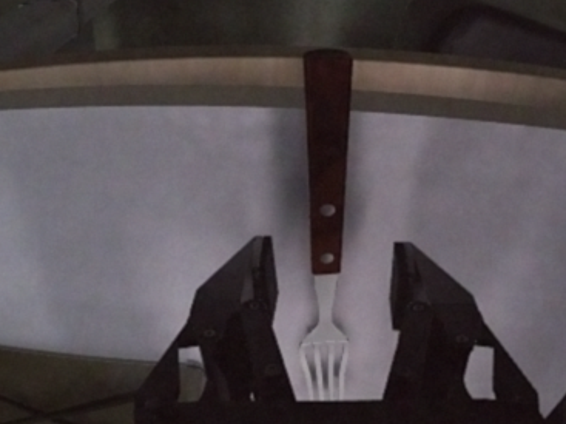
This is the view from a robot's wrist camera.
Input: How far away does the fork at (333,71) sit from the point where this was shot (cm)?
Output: Around 14.9cm.
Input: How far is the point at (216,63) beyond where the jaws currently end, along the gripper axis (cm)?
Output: Around 3.1cm.
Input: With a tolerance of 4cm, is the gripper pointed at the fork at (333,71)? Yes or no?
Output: No.
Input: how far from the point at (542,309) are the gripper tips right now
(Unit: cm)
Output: Around 14.9cm.
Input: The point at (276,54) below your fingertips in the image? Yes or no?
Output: No.
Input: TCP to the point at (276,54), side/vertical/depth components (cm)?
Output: 2.2cm left; 7.3cm up; 3.6cm forward.
